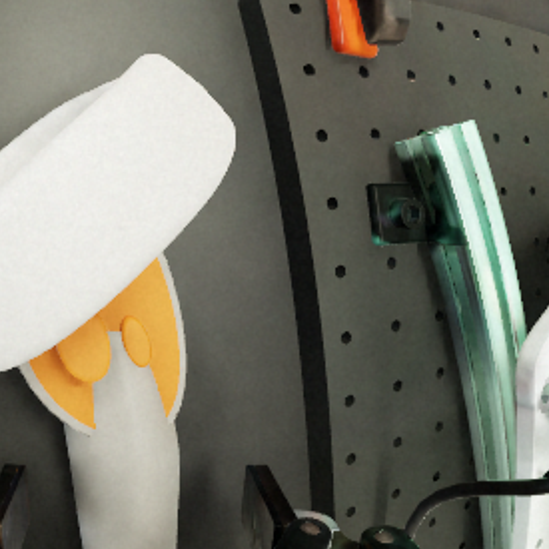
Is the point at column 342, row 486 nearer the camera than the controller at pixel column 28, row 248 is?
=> No.
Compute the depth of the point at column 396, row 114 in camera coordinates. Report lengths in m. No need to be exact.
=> 0.22 meters.
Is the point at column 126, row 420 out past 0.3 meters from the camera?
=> No.
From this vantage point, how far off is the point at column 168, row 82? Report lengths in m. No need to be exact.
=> 0.11 meters.
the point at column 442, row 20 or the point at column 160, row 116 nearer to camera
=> The point at column 160, row 116.
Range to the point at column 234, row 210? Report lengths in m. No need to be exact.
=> 0.20 meters.
